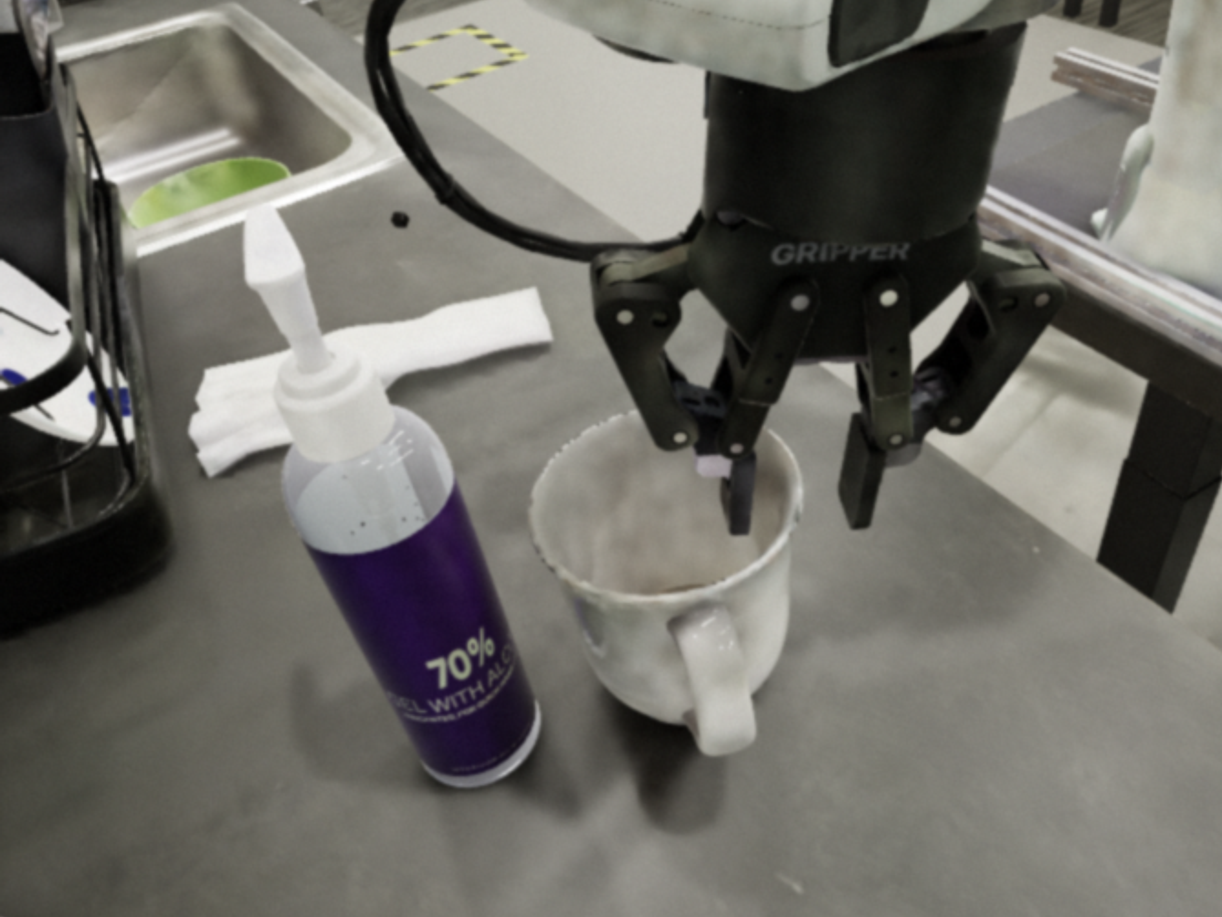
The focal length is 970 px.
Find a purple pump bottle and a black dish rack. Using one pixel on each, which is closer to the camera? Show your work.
Purple pump bottle: pixel (402, 532), depth ≈ 27.0 cm
Black dish rack: pixel (70, 547), depth ≈ 41.5 cm
Depths: 27.0 < 41.5
Answer: purple pump bottle
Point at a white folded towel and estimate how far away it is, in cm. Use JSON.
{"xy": [483, 326], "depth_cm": 57.1}
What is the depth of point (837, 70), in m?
0.168
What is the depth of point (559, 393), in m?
0.528
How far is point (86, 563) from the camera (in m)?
0.425
